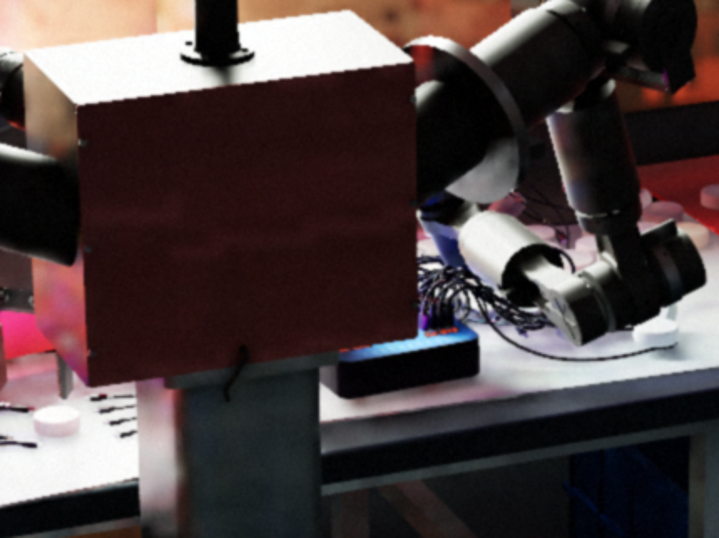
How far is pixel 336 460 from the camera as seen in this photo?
419.2 centimetres

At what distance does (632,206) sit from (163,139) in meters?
0.643

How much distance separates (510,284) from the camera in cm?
418.4

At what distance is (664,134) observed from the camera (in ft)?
16.820

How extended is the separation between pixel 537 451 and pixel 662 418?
0.139 m

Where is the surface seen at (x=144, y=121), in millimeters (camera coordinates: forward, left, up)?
(3543, 186, 128)

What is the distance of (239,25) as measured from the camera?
3.723m

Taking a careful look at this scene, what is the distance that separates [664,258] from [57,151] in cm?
75.0

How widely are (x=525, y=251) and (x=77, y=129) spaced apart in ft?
2.505

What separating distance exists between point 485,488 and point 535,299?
174.0cm

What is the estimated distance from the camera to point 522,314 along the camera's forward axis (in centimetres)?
439.3

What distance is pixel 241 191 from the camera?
3.598 metres

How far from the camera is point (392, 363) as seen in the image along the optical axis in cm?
430.2

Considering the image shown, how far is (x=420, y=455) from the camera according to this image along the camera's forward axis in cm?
422.7

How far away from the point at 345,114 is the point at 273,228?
0.119m

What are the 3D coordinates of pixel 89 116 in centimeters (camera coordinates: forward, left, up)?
(352.3, 23.3, 13.2)

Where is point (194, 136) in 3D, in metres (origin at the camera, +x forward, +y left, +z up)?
(3.565, 0.144, 0.116)

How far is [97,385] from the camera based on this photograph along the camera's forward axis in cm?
361.1
